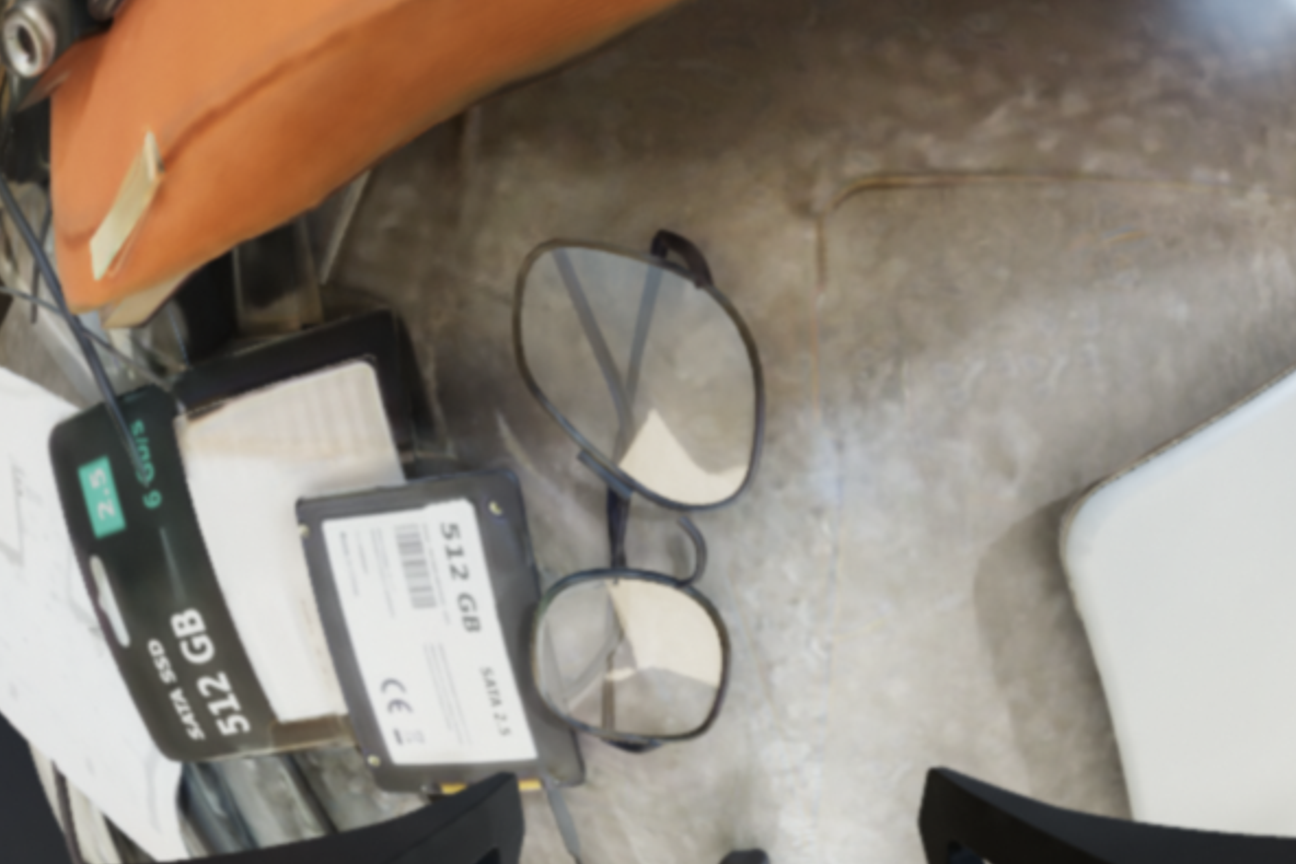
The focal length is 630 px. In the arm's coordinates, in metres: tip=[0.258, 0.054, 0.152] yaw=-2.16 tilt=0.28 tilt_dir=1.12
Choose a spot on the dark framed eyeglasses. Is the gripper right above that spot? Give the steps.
Dark framed eyeglasses: at (631, 679)
Where the gripper would land: (776, 672)
Gap right in the picture ≈ -0.035 m
Gap up in the picture ≈ -0.002 m
Picture right, in the arm's axes = (cos(yaw), sin(yaw)) = (cos(-2.16), sin(-2.16)) = (-0.556, -0.831)
Picture up, in the arm's axes = (-sin(yaw), cos(yaw)) = (0.831, -0.556)
Move = gap right * picture right + gap up * picture up = -0.035 * (-0.556, -0.831) + (-0.002) * (0.831, -0.556) = (0.018, 0.030) m
New position = tip + move = (0.258, 0.054) + (0.018, 0.030) = (0.276, 0.084) m
Length of the move = sqrt(0.018^2 + 0.030^2) = 0.035 m
Lined up (within 0.02 m)? 0.035 >= 0.02, so no
